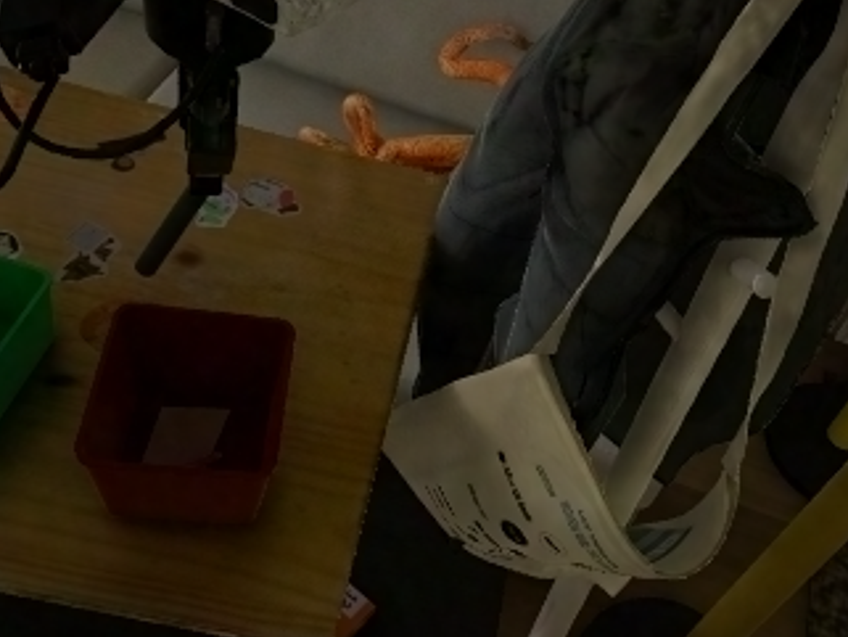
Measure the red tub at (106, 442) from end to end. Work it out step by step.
True size ≈ 15.1 cm
Endpoints: (170, 517), (194, 309)
Size in pixels = √((194 − 170)² + (517 − 309)²) = 209 px
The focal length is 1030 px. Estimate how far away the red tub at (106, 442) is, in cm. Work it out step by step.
Depth = focal length × true size / size in pixels = 1030 × 15.1 / 209 = 74.4 cm
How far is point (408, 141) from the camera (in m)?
1.597
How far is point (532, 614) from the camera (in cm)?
176.4
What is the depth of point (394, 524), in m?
1.363
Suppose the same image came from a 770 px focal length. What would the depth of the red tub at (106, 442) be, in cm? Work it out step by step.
Depth = focal length × true size / size in pixels = 770 × 15.1 / 209 = 55.6 cm
